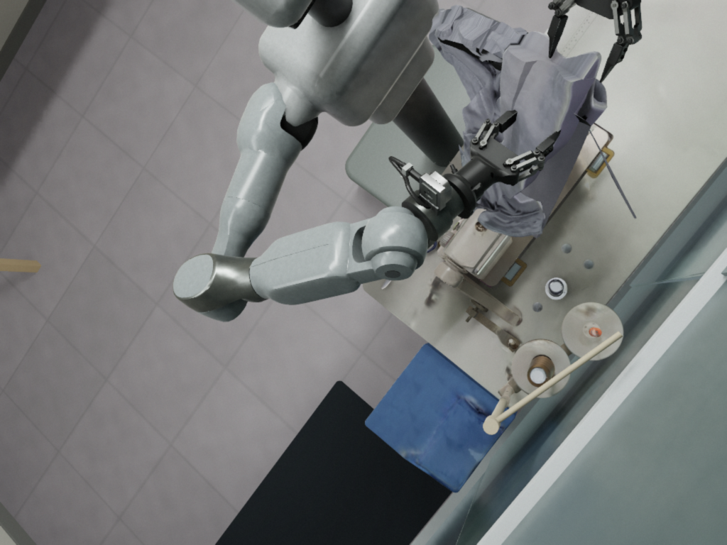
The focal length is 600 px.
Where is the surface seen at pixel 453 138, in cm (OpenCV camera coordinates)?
(27.9, -41.9, 188.1)

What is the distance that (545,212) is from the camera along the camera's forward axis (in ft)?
4.161

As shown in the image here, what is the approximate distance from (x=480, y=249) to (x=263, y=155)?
552 millimetres

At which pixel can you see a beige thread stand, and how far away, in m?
[575, 318], 1.323 m

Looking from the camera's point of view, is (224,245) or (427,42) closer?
(224,245)

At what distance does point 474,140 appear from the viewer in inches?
35.61

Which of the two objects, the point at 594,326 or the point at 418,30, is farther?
the point at 594,326

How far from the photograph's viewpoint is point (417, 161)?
2.135 meters

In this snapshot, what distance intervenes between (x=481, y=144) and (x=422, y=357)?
0.858 metres

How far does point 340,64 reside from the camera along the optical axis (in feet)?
3.411

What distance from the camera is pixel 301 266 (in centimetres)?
90.0

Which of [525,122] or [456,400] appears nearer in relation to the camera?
[525,122]

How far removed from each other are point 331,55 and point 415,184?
1.125m

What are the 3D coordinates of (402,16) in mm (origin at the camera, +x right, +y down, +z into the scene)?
(68, -450, 1062)

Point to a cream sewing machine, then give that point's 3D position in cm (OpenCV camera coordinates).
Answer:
(450, 277), at (19.9, 1.1, 138.5)

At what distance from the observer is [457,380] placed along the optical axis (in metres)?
1.616

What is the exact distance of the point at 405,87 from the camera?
4.299ft

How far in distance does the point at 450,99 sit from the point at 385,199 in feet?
1.356

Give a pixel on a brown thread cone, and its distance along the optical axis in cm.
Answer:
[537,377], 122.0 cm

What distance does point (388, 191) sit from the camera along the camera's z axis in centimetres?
216.4
